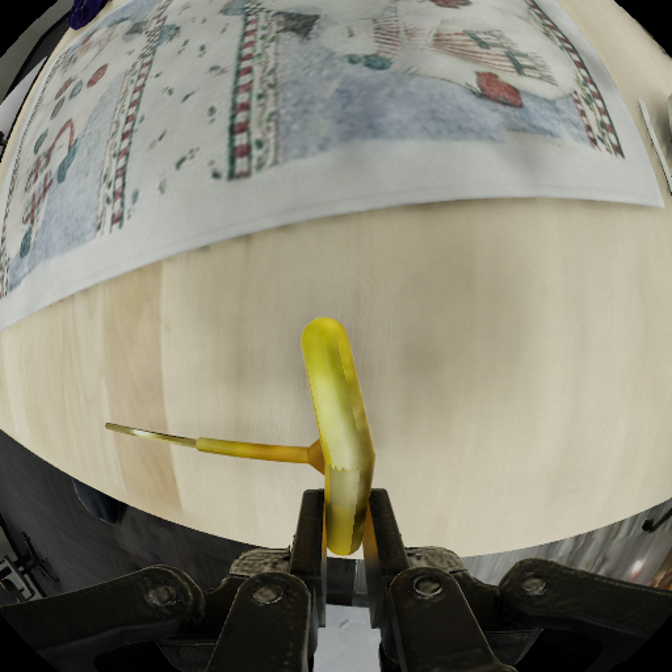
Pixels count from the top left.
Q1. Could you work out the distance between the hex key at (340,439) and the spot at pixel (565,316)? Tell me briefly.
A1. The distance is about 100 millimetres.

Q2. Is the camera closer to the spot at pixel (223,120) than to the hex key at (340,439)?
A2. nope

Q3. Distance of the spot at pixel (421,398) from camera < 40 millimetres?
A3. nope

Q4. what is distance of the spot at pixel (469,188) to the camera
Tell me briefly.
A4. The camera is 95 millimetres from the spot at pixel (469,188).

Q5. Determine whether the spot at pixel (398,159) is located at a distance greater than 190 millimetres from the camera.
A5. nope

